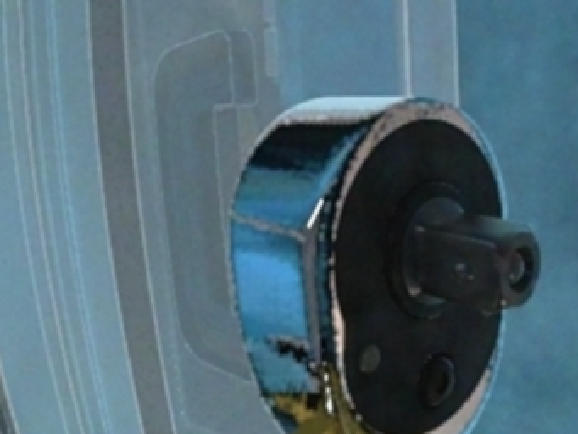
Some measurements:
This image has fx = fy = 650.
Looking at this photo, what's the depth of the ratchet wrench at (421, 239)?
53 millimetres
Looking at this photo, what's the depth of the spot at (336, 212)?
49 millimetres
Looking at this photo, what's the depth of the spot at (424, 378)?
57 millimetres
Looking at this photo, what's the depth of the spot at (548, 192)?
195 millimetres
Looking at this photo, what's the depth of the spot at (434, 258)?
52 millimetres
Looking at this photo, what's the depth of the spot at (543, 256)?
200 millimetres
